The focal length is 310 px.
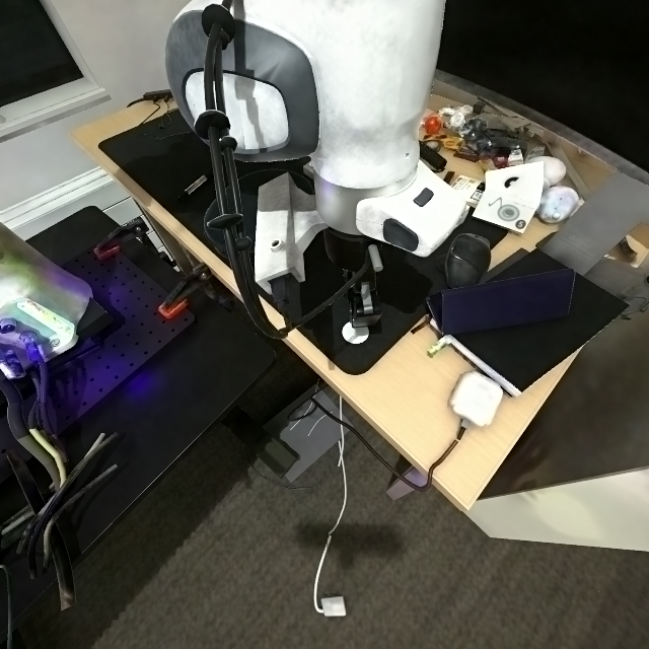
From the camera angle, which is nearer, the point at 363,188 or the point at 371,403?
the point at 363,188

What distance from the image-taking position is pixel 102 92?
37.11 inches

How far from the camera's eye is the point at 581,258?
18.16 inches

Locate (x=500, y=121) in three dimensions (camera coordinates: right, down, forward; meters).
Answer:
(0.393, -0.454, 0.701)

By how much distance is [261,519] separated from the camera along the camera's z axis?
0.981m

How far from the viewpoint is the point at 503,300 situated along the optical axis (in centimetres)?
38.5

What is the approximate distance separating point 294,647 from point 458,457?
2.847 ft

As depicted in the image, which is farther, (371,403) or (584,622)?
(584,622)

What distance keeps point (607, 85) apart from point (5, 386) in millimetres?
895

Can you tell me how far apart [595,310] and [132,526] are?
1.302 metres

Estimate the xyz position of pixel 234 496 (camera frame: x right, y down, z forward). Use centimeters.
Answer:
(-29.2, 55.9, 102.0)

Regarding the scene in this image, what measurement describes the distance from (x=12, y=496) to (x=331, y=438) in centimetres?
83.9

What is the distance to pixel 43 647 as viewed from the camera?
0.851 metres

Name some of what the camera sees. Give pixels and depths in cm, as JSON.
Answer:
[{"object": "dark grey computer mouse", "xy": [462, 269], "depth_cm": 45.2}, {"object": "black notebook", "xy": [530, 351], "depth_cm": 38.5}, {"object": "white charger", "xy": [474, 395], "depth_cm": 36.7}, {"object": "dark blue case", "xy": [474, 312], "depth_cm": 39.0}]

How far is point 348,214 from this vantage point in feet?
0.845

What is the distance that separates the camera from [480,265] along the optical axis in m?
0.454

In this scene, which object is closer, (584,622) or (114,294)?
(114,294)

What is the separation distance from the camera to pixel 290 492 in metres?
1.017
